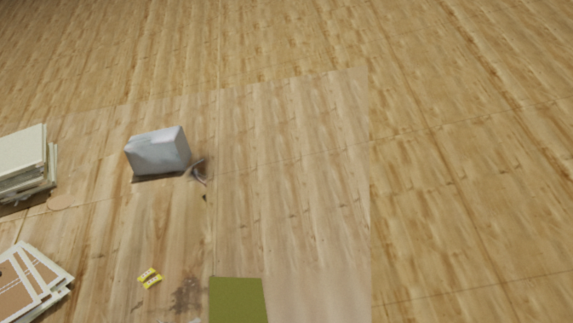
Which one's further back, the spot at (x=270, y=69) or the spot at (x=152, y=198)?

the spot at (x=270, y=69)

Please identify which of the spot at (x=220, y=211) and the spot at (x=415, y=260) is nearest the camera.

the spot at (x=415, y=260)

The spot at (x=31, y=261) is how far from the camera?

about 1.72 m

